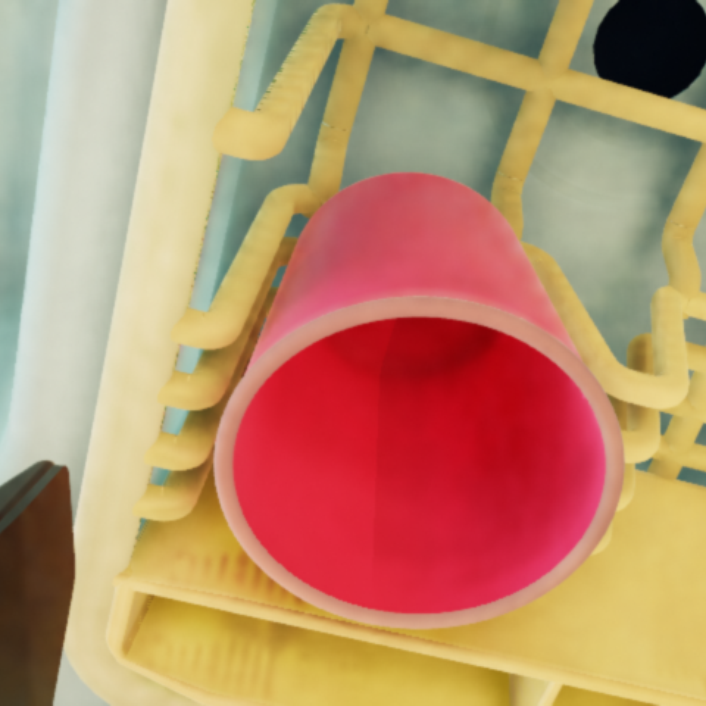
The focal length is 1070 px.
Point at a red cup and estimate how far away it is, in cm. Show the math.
Pixel: (431, 497)
Endpoints: (295, 245), (504, 613)
Apparent span = √((504 - 295)² + (613 - 245)²) = 423 px
Physical span ≈ 4.9 cm
Distance = focal length · physical span / apparent span = 1070 · 4.9 / 423 = 12.4 cm
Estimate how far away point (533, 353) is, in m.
0.14
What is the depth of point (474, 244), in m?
0.12
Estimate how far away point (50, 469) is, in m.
0.10
